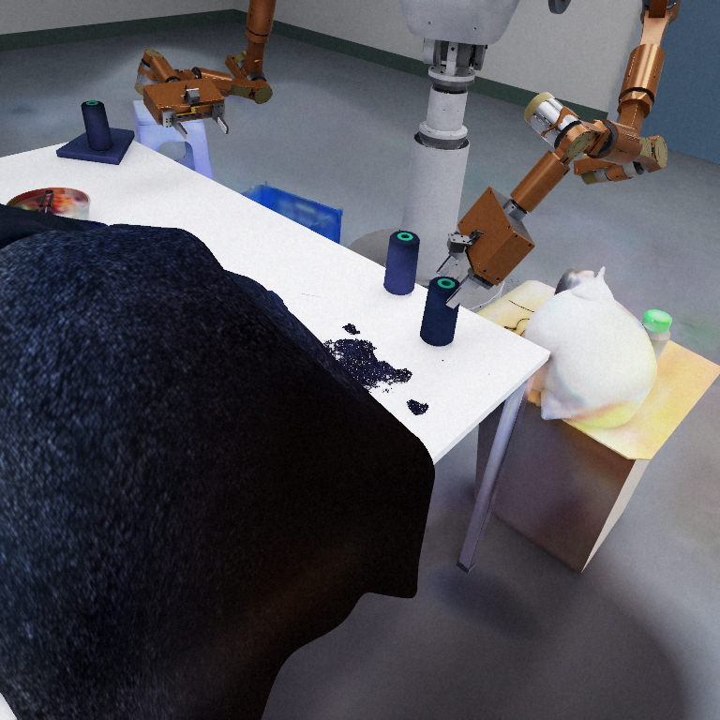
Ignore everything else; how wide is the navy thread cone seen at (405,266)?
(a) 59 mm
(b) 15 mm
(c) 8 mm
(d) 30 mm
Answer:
a
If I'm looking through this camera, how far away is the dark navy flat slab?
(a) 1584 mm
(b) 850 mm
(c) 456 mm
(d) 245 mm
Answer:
a
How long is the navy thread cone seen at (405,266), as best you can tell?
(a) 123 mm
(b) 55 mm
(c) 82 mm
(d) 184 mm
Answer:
a
